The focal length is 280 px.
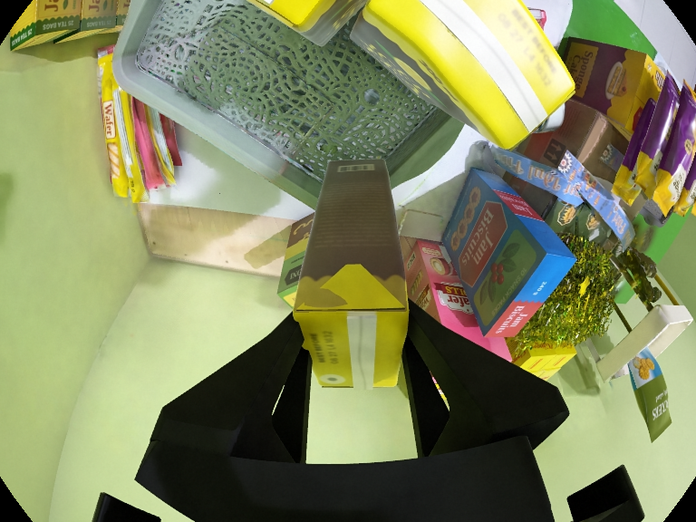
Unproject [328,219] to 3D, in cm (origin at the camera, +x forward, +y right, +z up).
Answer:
(12.3, -0.9, 1.8)

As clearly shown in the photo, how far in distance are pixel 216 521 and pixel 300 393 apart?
0.214 ft

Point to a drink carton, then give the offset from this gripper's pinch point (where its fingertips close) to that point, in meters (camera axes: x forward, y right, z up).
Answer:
[455, 72], offset (-0.056, 0.026, 0.071)

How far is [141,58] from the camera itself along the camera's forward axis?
0.433 ft

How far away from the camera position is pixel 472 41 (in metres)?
0.053

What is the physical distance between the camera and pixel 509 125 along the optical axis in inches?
2.73

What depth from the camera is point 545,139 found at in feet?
0.981

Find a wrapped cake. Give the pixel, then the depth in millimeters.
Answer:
[647, 178], 181 millimeters

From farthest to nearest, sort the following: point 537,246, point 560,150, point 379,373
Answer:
point 560,150 > point 537,246 > point 379,373

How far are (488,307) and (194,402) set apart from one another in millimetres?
332

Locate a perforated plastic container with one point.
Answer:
(303, 187)

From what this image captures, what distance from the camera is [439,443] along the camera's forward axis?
0.205ft

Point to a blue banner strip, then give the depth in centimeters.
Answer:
(588, 186), 25.9 centimeters

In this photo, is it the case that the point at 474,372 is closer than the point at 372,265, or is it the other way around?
the point at 474,372

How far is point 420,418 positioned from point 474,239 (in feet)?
1.044

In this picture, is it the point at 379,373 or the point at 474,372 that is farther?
the point at 379,373

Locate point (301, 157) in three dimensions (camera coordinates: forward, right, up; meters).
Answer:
(0.200, -0.035, 0.078)

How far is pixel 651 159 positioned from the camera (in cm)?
16.7

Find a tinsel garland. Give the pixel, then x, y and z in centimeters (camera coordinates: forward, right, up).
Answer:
[572, 312], at (30.2, 31.3, -7.1)

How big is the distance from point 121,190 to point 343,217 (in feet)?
1.320

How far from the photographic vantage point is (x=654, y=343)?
414 mm

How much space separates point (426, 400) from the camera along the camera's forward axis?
0.089 metres
